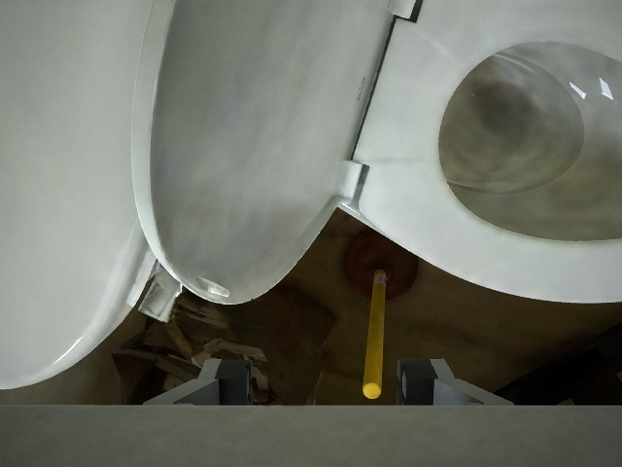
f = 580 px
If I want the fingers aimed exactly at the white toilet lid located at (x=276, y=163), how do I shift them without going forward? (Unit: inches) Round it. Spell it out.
left one inch, up two inches
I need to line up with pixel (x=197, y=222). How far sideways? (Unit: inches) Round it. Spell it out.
left three inches
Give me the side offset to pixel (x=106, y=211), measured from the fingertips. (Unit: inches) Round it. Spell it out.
left five inches
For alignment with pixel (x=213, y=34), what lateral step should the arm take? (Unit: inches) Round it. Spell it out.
left two inches
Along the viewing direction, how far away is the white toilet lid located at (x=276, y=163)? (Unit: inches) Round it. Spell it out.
seventeen inches
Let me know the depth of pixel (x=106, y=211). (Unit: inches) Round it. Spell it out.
twelve inches
